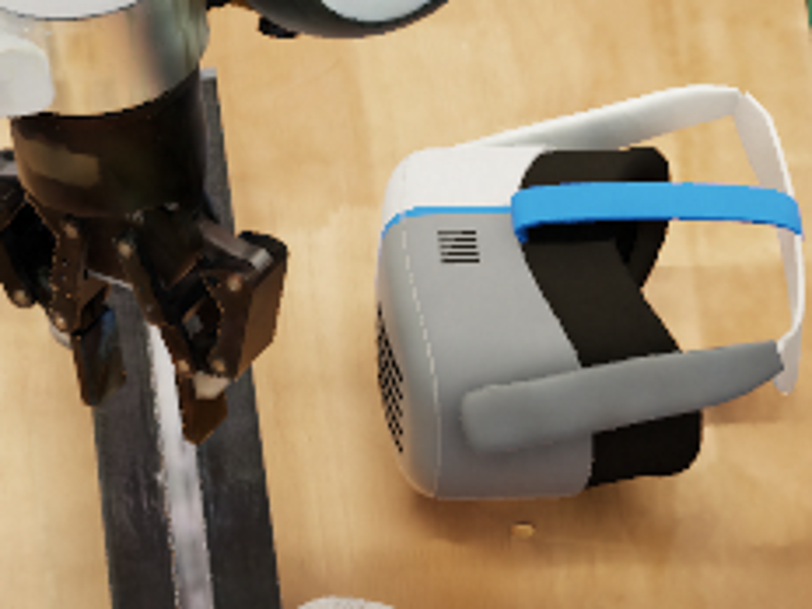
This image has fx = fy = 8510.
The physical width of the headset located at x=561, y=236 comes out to 0.6 ft.
